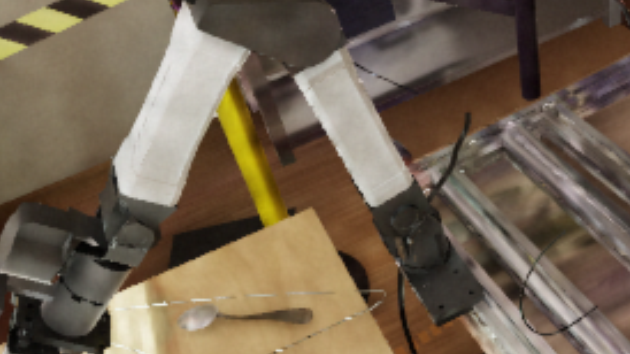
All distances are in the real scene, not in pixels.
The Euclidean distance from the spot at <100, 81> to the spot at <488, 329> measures 2.00 meters.
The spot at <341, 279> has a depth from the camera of 1.01 meters.
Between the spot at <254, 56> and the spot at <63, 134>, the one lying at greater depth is the spot at <63, 134>.
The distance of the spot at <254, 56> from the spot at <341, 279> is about 1.30 meters.
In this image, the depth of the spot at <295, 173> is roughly 2.41 meters.
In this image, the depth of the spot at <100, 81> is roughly 2.58 meters.
